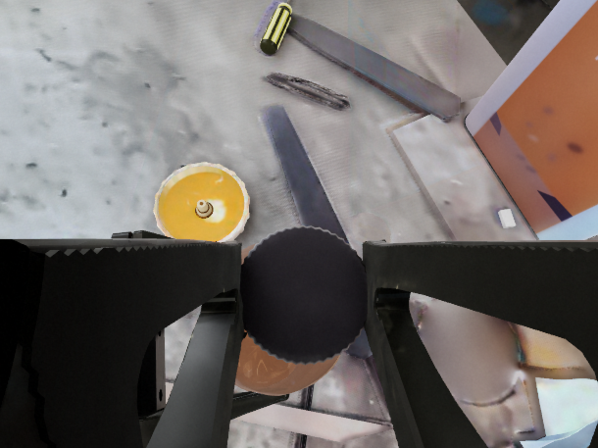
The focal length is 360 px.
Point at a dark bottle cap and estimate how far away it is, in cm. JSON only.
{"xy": [314, 284], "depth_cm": 7.8}
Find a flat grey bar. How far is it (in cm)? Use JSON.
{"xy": [443, 105], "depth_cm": 43.0}
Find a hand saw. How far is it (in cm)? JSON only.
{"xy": [288, 150], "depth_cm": 42.9}
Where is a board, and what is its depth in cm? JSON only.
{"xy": [473, 182], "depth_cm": 40.2}
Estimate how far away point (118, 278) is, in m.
0.02
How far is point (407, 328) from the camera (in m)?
0.07
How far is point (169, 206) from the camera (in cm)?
40.0
